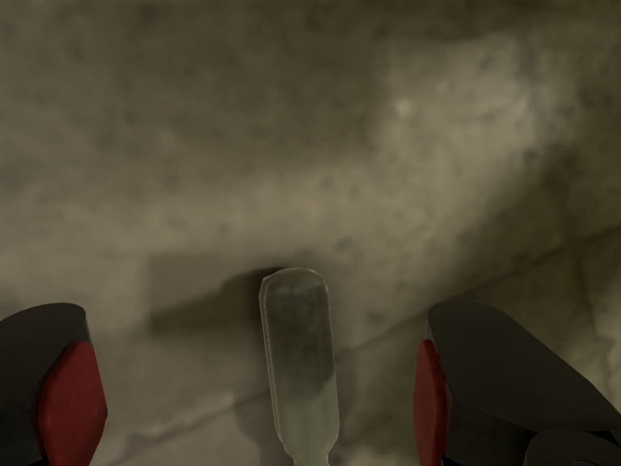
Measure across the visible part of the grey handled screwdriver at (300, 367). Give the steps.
Actual size ≈ 2.9 cm
Opposite edges: (268, 370), (334, 364)
Size in the image = sqrt((334 - 268)^2 + (370 - 364)^2) = 66 px
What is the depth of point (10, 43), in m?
0.16
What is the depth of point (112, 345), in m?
0.19
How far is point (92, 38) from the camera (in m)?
0.16
